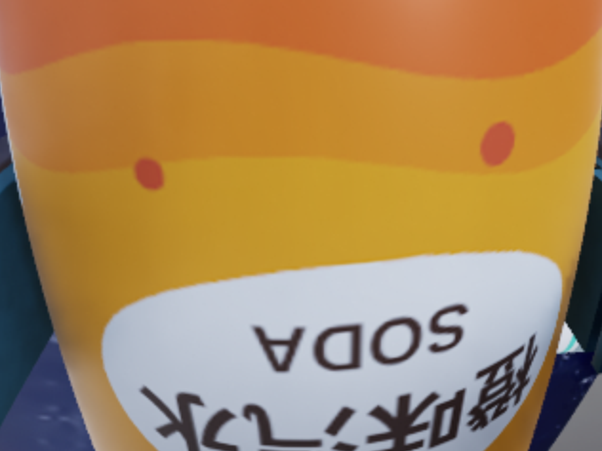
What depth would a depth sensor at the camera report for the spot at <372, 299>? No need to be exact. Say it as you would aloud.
Four centimetres

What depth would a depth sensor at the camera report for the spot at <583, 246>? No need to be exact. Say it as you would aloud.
Six centimetres

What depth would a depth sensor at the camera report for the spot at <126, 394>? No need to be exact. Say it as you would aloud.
Five centimetres

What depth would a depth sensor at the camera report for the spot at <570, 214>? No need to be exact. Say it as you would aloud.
Four centimetres

